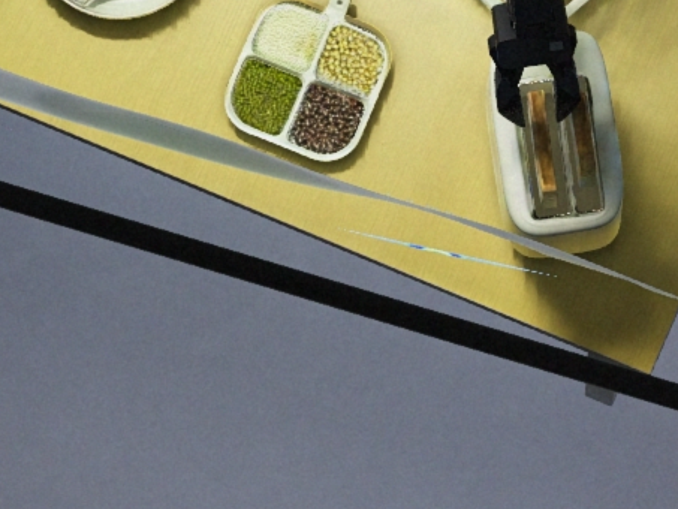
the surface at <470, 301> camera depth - 15.0 feet.
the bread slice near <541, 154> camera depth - 14.5 feet.
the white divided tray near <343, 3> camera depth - 15.2 feet.
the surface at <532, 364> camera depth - 11.0 feet.
